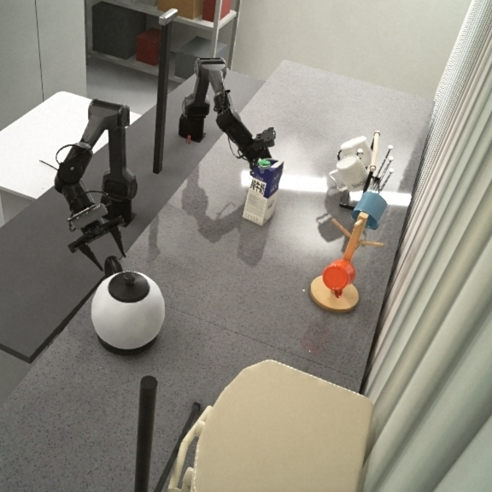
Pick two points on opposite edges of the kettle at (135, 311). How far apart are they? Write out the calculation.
Actual span ≈ 16.7 cm
Opposite edges: (93, 297), (162, 320)
Span in pixels = √((162 − 93)² + (320 − 297)²) = 73 px
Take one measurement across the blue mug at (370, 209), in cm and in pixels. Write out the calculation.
Actual span ≈ 6.6 cm
Opposite edges: (358, 202), (381, 216)
Span in pixels = √((381 − 358)² + (216 − 202)²) = 27 px
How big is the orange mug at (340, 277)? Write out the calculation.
Actual span ≈ 6.8 cm
Opposite edges: (329, 265), (348, 285)
Span in pixels = √((348 − 329)² + (285 − 265)²) = 28 px
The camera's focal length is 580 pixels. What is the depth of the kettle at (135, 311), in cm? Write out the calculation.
Distance from the camera = focal length × actual span / span in pixels = 580 × 16.7 / 73 = 132.7 cm
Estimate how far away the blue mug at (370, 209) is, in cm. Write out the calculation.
Distance from the camera = focal length × actual span / span in pixels = 580 × 6.6 / 27 = 141.8 cm
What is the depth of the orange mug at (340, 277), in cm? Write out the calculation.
Distance from the camera = focal length × actual span / span in pixels = 580 × 6.8 / 28 = 140.9 cm
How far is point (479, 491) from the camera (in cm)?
42.1
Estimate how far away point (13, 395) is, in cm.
125.2
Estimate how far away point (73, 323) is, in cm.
142.0
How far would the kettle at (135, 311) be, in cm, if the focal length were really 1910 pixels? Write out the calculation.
Distance from the camera = focal length × actual span / span in pixels = 1910 × 16.7 / 73 = 436.9 cm
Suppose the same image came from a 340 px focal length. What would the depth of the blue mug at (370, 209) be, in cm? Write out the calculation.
Distance from the camera = focal length × actual span / span in pixels = 340 × 6.6 / 27 = 83.1 cm
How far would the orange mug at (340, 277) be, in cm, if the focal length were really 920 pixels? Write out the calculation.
Distance from the camera = focal length × actual span / span in pixels = 920 × 6.8 / 28 = 223.4 cm
